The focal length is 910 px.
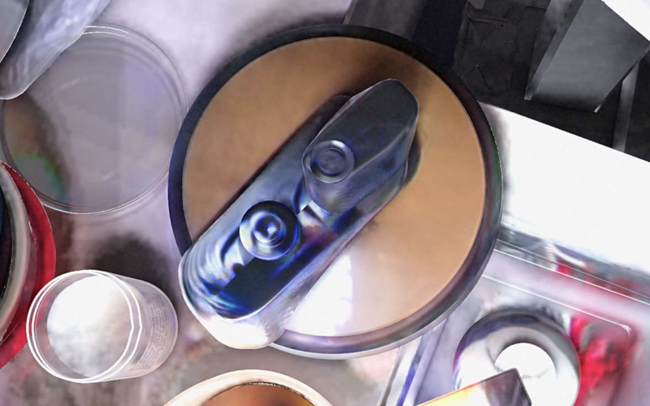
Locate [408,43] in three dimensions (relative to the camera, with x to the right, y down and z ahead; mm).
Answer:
(73, -138, 790)

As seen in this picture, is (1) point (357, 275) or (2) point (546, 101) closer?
(1) point (357, 275)

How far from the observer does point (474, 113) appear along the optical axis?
77.6 centimetres

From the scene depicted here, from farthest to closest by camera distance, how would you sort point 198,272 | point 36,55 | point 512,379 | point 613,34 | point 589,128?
point 589,128, point 613,34, point 36,55, point 198,272, point 512,379

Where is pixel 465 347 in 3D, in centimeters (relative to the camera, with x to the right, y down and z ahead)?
(13.2, 13.5, 85.3)

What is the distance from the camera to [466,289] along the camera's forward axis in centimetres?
77.2

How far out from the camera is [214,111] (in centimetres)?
78.5

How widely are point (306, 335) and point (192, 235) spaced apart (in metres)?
0.128

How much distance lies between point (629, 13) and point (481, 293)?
1.185ft

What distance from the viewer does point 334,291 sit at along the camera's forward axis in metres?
0.748

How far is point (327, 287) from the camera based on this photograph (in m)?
0.748

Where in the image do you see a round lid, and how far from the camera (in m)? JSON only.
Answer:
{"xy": [92, 156], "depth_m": 0.830}

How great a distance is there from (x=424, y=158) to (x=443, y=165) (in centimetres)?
1.7

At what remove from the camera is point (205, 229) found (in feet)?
2.521

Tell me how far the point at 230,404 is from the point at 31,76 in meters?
0.349

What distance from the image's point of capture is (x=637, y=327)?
851 mm

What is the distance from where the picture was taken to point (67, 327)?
0.720m

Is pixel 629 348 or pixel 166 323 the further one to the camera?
pixel 629 348
